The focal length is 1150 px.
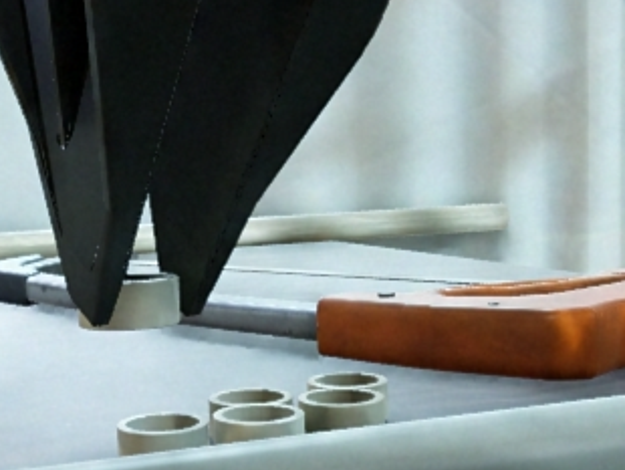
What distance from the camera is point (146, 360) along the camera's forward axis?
397 millimetres

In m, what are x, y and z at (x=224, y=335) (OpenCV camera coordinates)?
(-0.034, 0.039, 0.446)

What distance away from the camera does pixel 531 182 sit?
978mm

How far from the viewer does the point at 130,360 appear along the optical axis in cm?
39.7

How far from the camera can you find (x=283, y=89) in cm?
21.7

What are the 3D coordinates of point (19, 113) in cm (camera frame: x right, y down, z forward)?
(-20.5, -8.5, 79.0)

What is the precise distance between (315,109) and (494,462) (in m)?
0.075

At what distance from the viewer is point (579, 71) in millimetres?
993

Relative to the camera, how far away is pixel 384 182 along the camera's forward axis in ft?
3.013

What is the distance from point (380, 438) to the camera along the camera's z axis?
0.197m

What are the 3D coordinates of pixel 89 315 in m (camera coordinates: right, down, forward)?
(-0.044, 0.016, 0.223)

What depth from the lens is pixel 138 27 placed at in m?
0.186

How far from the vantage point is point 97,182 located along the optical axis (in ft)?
0.702
